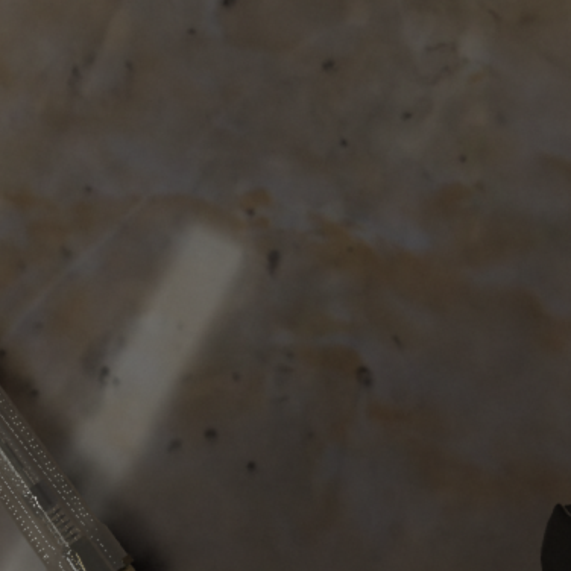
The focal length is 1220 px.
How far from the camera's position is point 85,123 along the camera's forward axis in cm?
25.0

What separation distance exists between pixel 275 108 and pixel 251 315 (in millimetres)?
42

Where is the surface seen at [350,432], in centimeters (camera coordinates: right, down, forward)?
(1.2, 2.9, 24.1)

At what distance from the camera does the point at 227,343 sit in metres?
0.245

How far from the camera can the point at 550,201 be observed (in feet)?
0.786

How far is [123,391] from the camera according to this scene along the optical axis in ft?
0.808

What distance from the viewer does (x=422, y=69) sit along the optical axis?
243 millimetres

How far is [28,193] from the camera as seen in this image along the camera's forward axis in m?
0.251

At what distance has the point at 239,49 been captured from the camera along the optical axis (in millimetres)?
247

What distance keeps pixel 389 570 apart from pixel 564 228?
74 millimetres

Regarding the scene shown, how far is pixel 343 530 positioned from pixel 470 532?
0.024 metres

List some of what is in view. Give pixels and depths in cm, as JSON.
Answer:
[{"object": "clear handled screwdriver", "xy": [107, 567], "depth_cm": 23.2}]

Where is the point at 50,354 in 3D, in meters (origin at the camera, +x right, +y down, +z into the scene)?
(-0.048, 0.014, 0.248)

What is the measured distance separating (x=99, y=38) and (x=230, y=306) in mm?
62

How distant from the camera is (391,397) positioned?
0.241 meters
